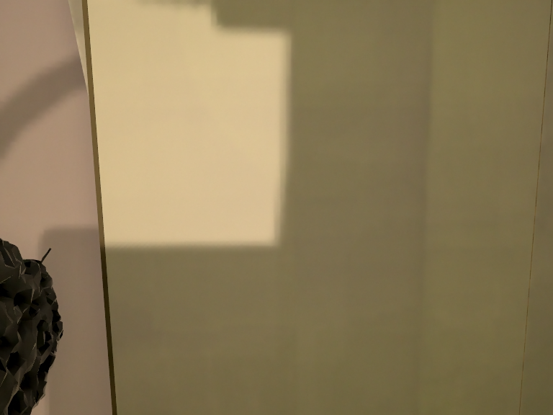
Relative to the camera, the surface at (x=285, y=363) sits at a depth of 81 millimetres.
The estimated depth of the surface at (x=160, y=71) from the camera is 70 millimetres.
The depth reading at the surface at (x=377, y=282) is 78 millimetres.
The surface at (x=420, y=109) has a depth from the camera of 74 millimetres.
